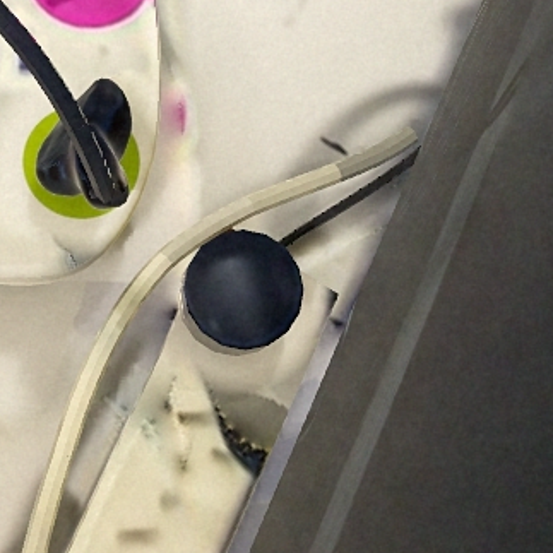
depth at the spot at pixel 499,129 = 29 centimetres
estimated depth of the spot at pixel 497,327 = 22 centimetres
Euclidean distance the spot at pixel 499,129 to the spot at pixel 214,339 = 13 centimetres
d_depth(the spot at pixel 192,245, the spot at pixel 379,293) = 6 centimetres
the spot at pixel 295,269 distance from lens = 40 centimetres
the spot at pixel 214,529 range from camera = 40 centimetres
